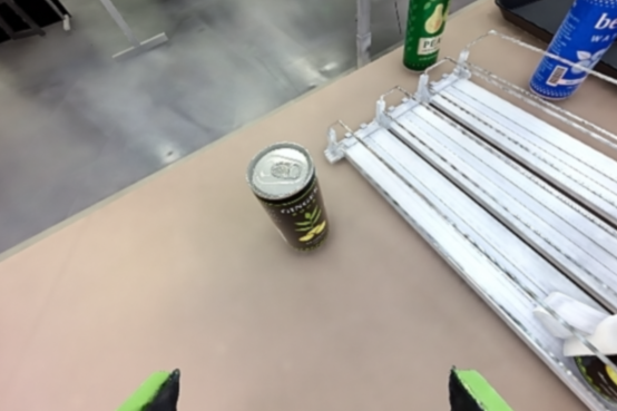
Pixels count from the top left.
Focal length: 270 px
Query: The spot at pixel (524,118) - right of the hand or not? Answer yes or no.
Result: Yes.
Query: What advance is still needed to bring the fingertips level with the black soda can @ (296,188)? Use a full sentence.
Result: In the pointing direction, the distance still to close between the jaws and the black soda can @ (296,188) is 92 mm.
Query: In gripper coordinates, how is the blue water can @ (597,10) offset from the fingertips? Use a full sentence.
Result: Relative to the jaws and in their own frame, the blue water can @ (597,10) is 277 mm right, 260 mm up and 142 mm forward.
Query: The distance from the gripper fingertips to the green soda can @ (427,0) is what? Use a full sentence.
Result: Right now, the green soda can @ (427,0) is 402 mm from the gripper tips.
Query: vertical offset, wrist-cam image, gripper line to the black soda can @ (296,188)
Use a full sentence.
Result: On the wrist cam picture, the black soda can @ (296,188) is away from where the fingers aim, vertically, by 78 mm up.
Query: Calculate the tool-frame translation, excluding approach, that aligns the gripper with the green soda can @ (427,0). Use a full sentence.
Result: The in-plane displacement from the gripper axis to the green soda can @ (427,0) amounts to 134 mm right and 321 mm up.
